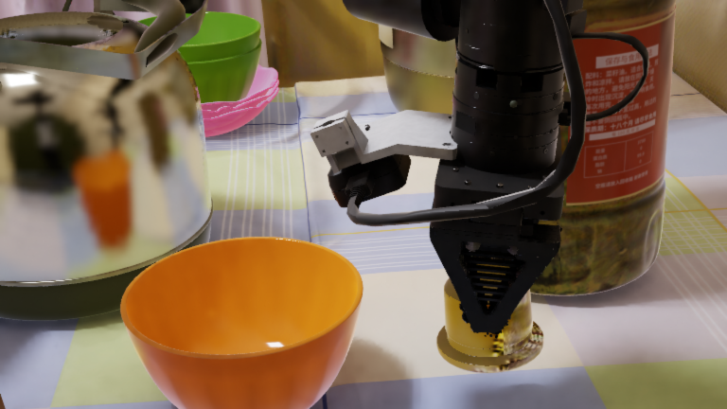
Operator: Could you estimate how far the orange bowl at (203, 304) is from the camera (centimeters)? Just the number.
Robot: 66.2
Operator: Depth estimate for point (478, 96), please. Give it in centimeters. Just the number.
Robot: 48.8
Operator: How far from the camera would you say point (8, 317) is (centimeters)? Just the number.
Robot: 71.8
Operator: Which sits further from the lens, point (88, 39) or the pink plate at (221, 123)?
Robot: pink plate at (221, 123)
